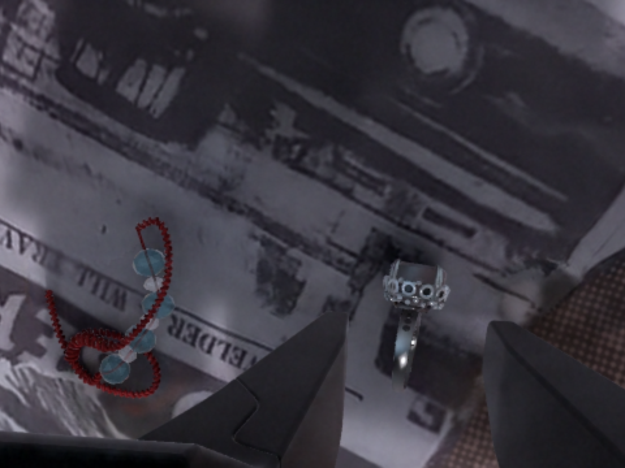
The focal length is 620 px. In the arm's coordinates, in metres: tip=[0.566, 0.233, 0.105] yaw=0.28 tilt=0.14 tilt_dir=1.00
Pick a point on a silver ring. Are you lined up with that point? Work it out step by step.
Silver ring: at (413, 286)
Where the gripper would land: (393, 291)
Offset right in the picture ≈ 0.005 m
Offset up in the picture ≈ 0.002 m
Picture right, in the arm's axes = (cos(yaw), sin(yaw)) = (cos(0.28), sin(0.28)) = (0.961, 0.276)
Picture up, in the arm's axes = (-sin(yaw), cos(yaw)) = (-0.276, 0.961)
Move = offset right × picture right + offset up × picture up = 0.005 × (0.961, 0.276) + 0.002 × (-0.276, 0.961) = (0.004, 0.003) m
Target = tip + move = (0.566, 0.233) + (0.004, 0.003) = (0.570, 0.236) m
Length of the move = √(0.004² + 0.003²) = 0.005 m
Lined up (within 0.02 m)? 0.005 < 0.02, so yes
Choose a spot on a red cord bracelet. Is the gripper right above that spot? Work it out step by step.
Red cord bracelet: at (120, 362)
Where the gripper would land: (393, 291)
Offset right in the picture ≈ -0.064 m
Offset up in the picture ≈ -0.023 m
Picture right, in the arm's axes = (cos(yaw), sin(yaw)) = (cos(0.28), sin(0.28)) = (0.961, 0.276)
Picture up, in the arm's axes = (-sin(yaw), cos(yaw)) = (-0.276, 0.961)
Move = offset right × picture right + offset up × picture up = -0.064 × (0.961, 0.276) + (-0.023) × (-0.276, 0.961) = (-0.055, -0.040) m
Target = tip + move = (0.566, 0.233) + (-0.055, -0.040) = (0.511, 0.193) m
Length of the move = √((-0.055)² + (-0.040)²) = 0.068 m
Lined up (within 0.02 m)? 0.068 ≥ 0.02, so no
